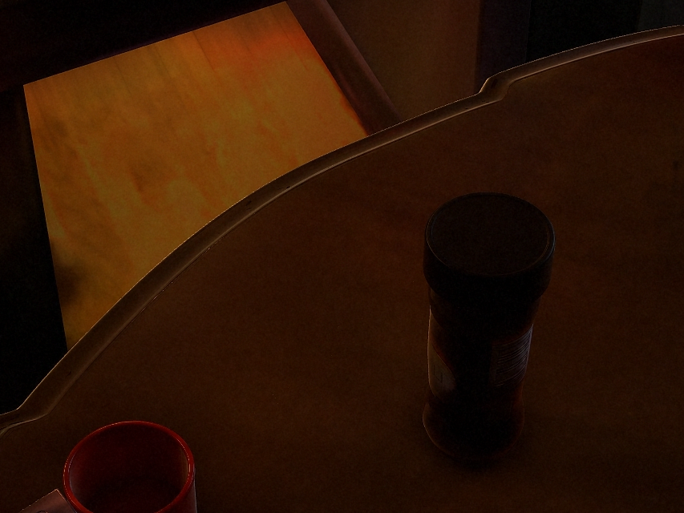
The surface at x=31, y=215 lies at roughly 107 cm from the camera.
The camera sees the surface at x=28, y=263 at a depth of 109 cm.
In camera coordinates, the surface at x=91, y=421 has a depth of 70 cm.
